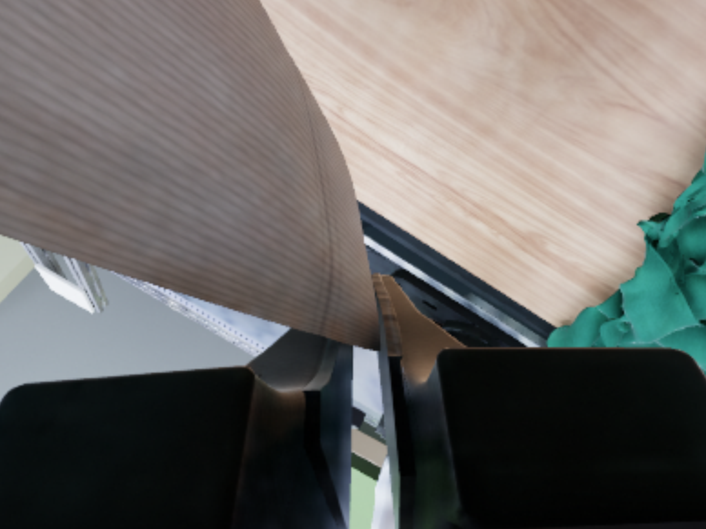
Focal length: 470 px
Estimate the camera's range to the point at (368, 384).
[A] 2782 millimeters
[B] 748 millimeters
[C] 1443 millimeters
[B]
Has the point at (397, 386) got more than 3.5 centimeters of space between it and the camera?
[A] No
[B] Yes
[B]
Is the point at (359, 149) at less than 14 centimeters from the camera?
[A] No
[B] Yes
[A]
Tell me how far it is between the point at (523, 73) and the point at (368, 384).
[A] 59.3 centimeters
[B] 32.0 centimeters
[A]
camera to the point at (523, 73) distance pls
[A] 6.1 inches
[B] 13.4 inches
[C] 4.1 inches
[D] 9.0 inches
[D]
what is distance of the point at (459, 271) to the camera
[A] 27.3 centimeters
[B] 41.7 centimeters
[B]
